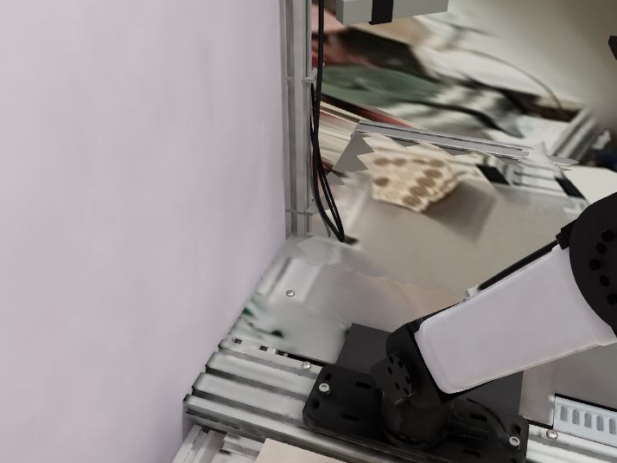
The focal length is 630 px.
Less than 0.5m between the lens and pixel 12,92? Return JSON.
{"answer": true}
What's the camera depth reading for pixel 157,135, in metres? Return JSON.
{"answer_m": 0.480}
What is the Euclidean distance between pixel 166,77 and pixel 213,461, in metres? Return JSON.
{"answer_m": 0.352}
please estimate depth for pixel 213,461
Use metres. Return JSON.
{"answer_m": 0.591}
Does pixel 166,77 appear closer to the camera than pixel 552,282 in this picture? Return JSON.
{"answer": false}
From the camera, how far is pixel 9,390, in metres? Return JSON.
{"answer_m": 0.378}
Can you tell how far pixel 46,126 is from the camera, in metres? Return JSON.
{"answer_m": 0.363}
